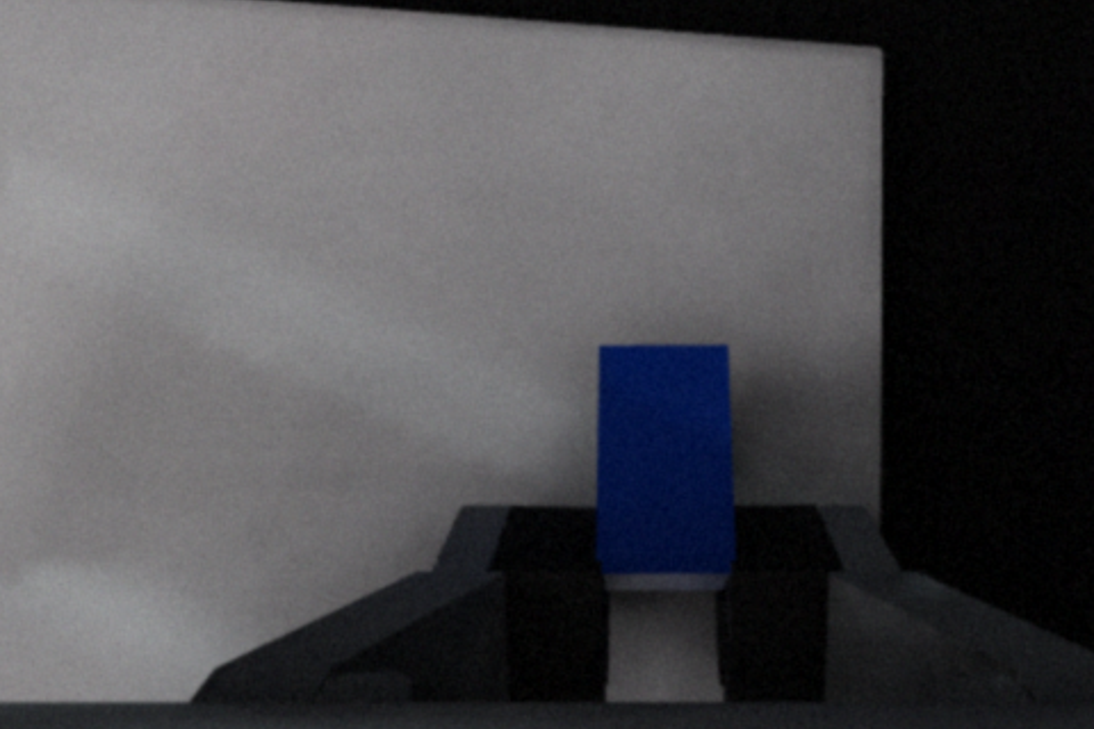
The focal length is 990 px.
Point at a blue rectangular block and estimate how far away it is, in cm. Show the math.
Position in the image: (659, 484)
Edges: (665, 343), (665, 589)
Apparent span = 589 - 343 = 246 px
Real span: about 2.3 cm
Distance from the camera = focal length * real span / apparent span = 990 * 2.3 / 246 = 9.3 cm
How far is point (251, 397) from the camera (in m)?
0.118
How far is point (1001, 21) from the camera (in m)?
0.146
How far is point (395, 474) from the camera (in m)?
0.115
